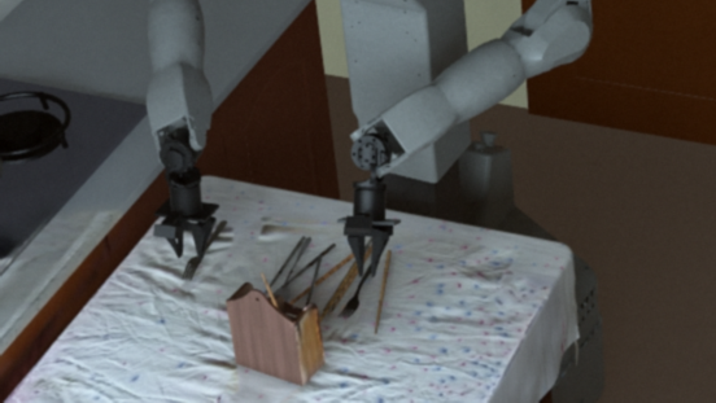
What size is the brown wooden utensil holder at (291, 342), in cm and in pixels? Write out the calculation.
Physical size ≈ 17.3 cm
Edge pixels: (228, 319), (322, 349)
Apparent size = √((322 − 228)² + (349 − 319)²) = 99 px
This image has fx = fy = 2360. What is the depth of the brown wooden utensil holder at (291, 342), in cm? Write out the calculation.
Distance = focal length × physical size ÷ apparent size = 2360 × 17.3 ÷ 99 = 412.4 cm
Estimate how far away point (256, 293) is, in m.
4.025
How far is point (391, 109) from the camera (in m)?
4.147
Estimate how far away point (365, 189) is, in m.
4.160
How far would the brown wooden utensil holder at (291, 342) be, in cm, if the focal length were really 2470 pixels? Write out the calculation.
Distance = focal length × physical size ÷ apparent size = 2470 × 17.3 ÷ 99 = 431.6 cm
